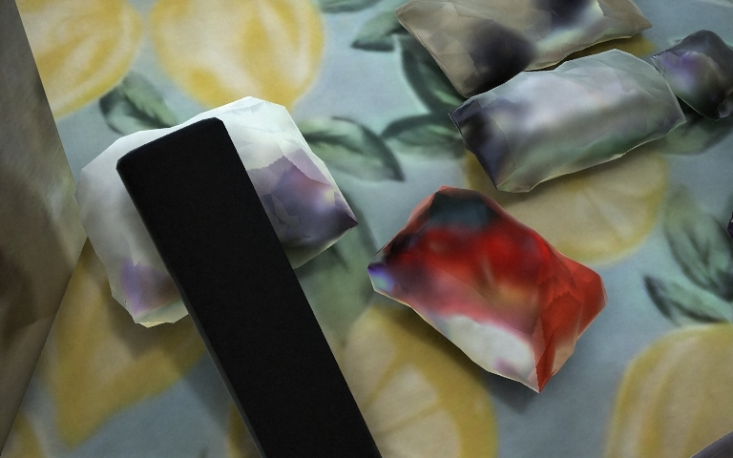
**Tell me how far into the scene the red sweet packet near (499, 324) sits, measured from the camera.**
Maybe 0.222 m.

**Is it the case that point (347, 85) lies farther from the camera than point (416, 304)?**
Yes

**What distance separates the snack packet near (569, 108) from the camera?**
Maybe 0.271 m.

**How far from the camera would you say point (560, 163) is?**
The camera is 0.273 m from point (560, 163).

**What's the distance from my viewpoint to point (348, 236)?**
The camera is 0.268 m from point (348, 236).

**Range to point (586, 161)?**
0.284 m or so.

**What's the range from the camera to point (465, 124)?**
Approximately 0.279 m.

